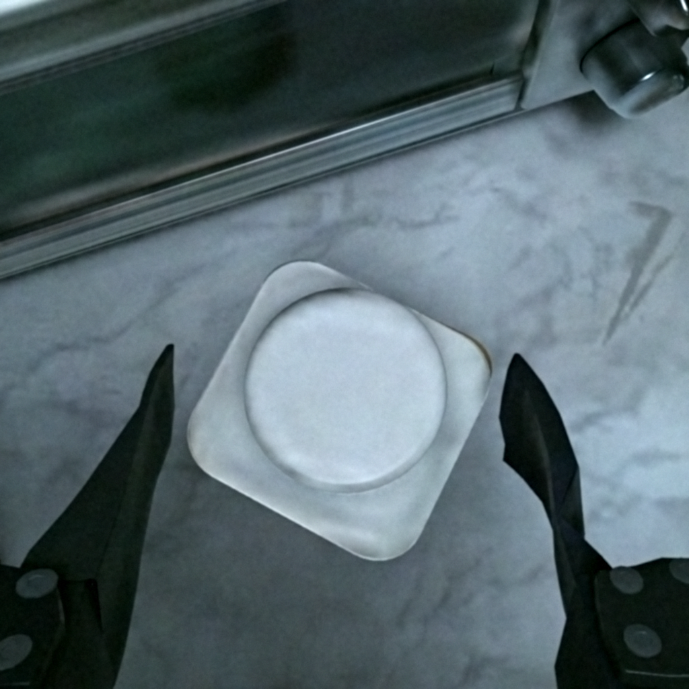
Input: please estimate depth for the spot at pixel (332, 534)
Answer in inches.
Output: Approximately 6.7 in
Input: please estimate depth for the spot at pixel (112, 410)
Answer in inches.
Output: Approximately 13.7 in
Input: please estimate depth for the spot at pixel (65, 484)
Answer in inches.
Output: Approximately 13.5 in
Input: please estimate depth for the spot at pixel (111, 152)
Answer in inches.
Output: Approximately 10.6 in
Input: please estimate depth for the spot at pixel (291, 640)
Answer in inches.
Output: Approximately 13.0 in
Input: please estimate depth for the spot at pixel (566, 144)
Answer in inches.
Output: Approximately 14.4 in
